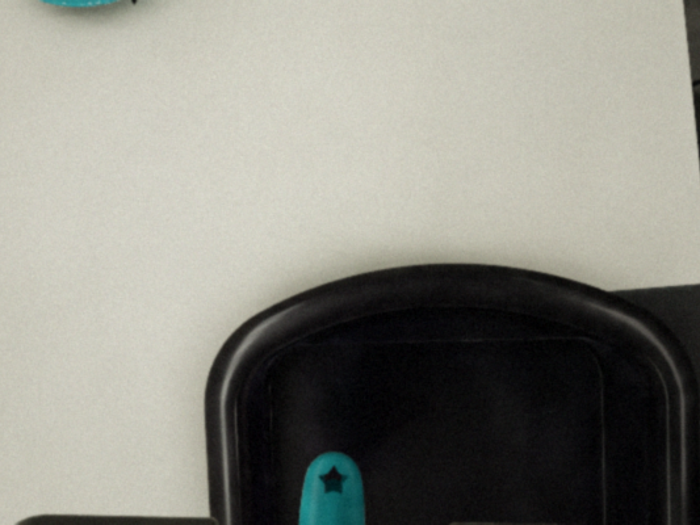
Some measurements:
Depth reading at the spot at pixel (5, 415), in cm? Format: JSON
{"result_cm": 18.3}
distance from the spot at pixel (653, 235) to the spot at pixel (5, 415), in cm? Format: JSON
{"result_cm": 25.4}
How far off is the spot at pixel (671, 492) from whoever took this picture, in cm? Format: JSON
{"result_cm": 15.0}
what's the real distance the spot at pixel (644, 496) to the spot at pixel (46, 299)
Use cm. Format: JSON
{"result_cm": 22.1}
What's the z-distance of the spot at pixel (459, 496) from the camera, in cm? Format: JSON
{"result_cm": 18.0}
How far is the spot at pixel (46, 299) from me, looking through this camera, in cm? Format: JSON
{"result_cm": 18.2}
